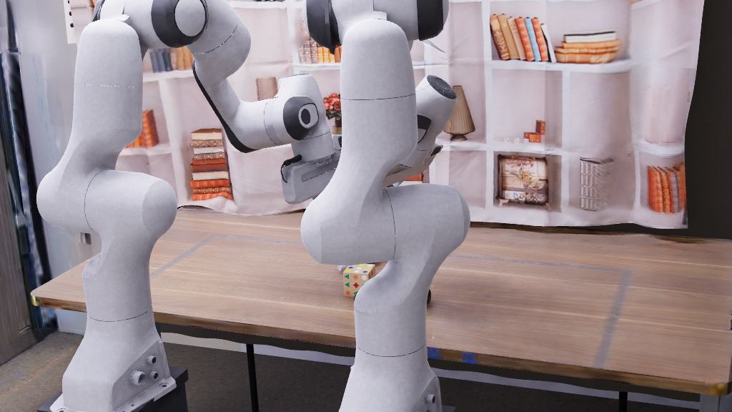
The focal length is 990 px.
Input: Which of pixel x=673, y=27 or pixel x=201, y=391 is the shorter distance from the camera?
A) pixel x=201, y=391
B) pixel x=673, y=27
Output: B) pixel x=673, y=27
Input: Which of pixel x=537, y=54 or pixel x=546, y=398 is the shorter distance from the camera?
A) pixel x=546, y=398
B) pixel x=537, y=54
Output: B) pixel x=537, y=54
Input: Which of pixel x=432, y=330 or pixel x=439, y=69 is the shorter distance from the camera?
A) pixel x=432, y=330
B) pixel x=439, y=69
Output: A) pixel x=432, y=330
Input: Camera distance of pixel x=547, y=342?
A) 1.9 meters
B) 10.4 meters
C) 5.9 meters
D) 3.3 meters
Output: A) 1.9 meters
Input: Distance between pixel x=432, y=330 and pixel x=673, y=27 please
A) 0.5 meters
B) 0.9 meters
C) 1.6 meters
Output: B) 0.9 meters
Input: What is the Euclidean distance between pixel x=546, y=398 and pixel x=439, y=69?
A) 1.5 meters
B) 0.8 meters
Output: A) 1.5 meters
